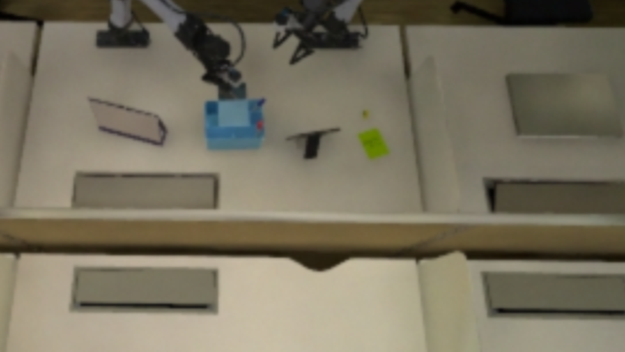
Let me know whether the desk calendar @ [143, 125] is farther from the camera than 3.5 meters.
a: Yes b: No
b: No
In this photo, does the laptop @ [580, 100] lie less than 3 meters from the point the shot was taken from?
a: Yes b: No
a: Yes
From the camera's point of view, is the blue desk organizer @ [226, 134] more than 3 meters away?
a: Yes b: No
b: No
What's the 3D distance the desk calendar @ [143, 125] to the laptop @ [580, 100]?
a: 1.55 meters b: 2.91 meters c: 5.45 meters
a: 1.55 meters
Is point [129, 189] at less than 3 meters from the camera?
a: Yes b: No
a: Yes
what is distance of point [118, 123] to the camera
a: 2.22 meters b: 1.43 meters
b: 1.43 meters
